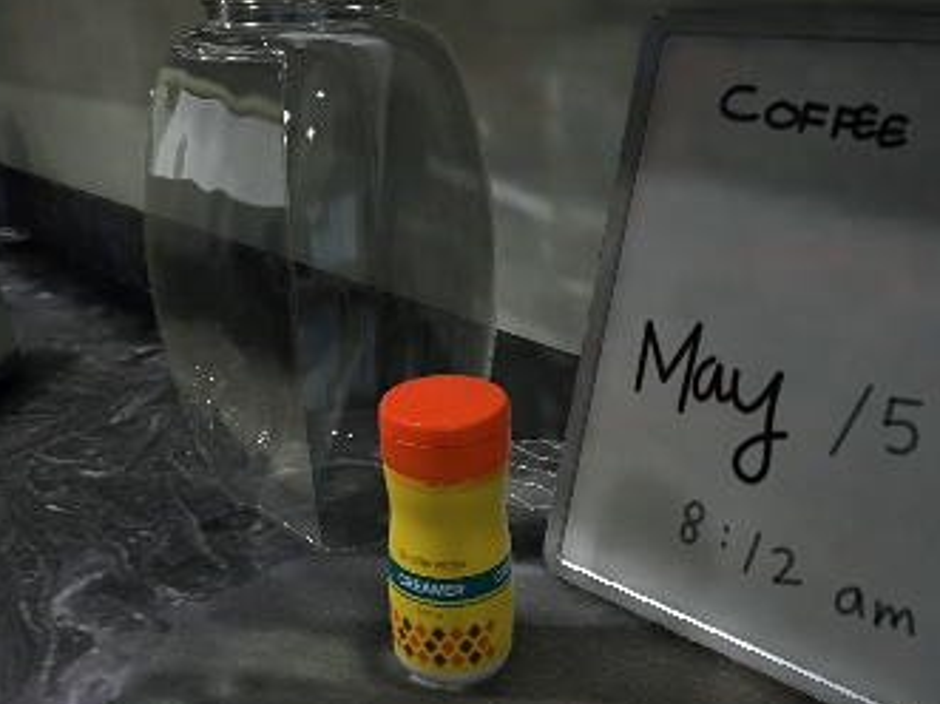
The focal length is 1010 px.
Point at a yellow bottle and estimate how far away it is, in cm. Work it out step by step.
Position in the image: (444, 560)
Endpoints: (389, 576), (513, 570)
Size in pixels = sqrt((513 - 389)^2 + (576 - 570)^2) = 124 px
True size: about 7.0 cm
Depth = focal length * true size / size in pixels = 1010 * 7.0 / 124 = 57.0 cm
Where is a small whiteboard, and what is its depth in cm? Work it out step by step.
Position in the image: (859, 464)
Endpoints: (800, 692), (931, 14)
Size in pixels = sqrt((931 - 800)^2 + (692 - 14)^2) = 691 px
True size: about 35.3 cm
Depth = focal length * true size / size in pixels = 1010 * 35.3 / 691 = 51.6 cm
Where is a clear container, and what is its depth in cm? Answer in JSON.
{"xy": [330, 217], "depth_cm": 55.7}
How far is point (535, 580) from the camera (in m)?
0.68
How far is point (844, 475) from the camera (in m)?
0.54
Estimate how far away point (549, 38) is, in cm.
67.2
